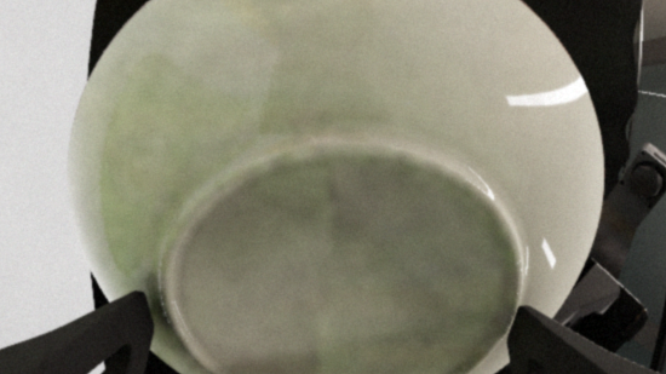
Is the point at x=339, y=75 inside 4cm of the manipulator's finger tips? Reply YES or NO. NO
